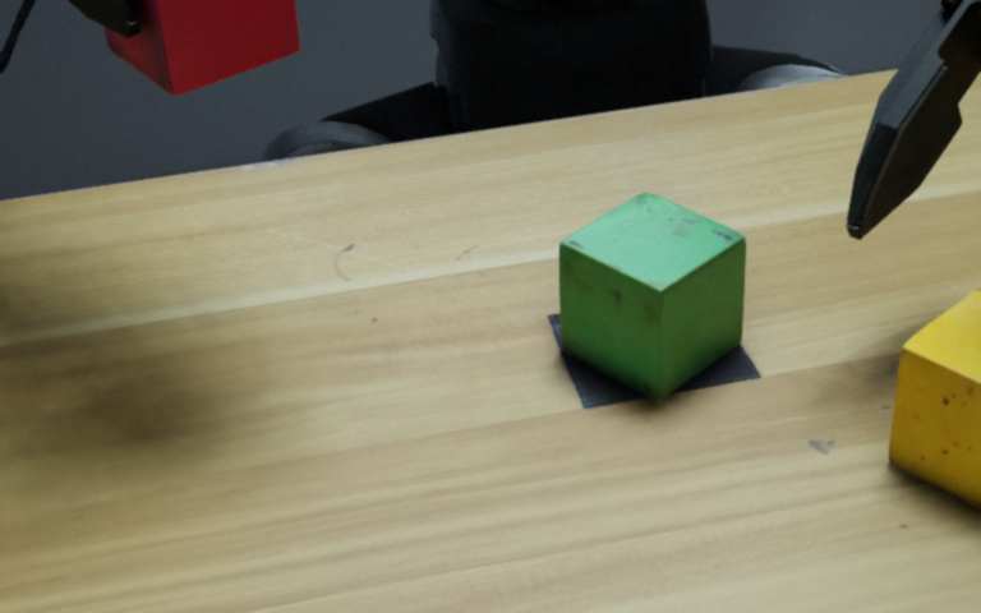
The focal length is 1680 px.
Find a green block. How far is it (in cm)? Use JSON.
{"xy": [668, 312], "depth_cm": 47.4}
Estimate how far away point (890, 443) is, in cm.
45.8
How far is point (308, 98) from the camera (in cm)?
232.6
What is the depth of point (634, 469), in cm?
46.6
